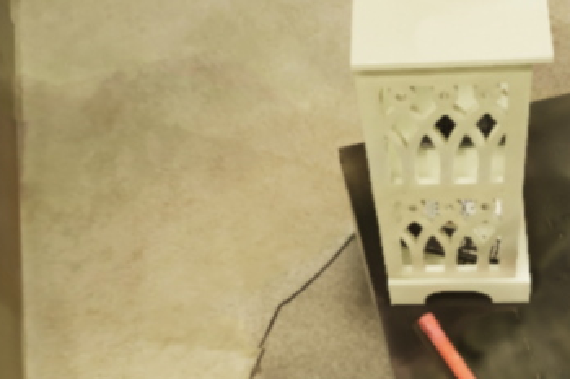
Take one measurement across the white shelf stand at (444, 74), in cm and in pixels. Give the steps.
Actual span: about 23.5 cm
Edges: (355, 76), (532, 73)
Apparent span = sqrt((532 - 355)^2 + (76 - 73)^2) = 177 px
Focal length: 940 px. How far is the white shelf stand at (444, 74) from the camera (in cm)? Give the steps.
Depth = focal length * actual span / apparent span = 940 * 23.5 / 177 = 124.8 cm
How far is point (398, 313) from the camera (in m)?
1.798
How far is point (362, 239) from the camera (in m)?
1.900
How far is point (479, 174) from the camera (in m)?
1.445
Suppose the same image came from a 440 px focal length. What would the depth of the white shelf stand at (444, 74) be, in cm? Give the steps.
Depth = focal length * actual span / apparent span = 440 * 23.5 / 177 = 58.4 cm
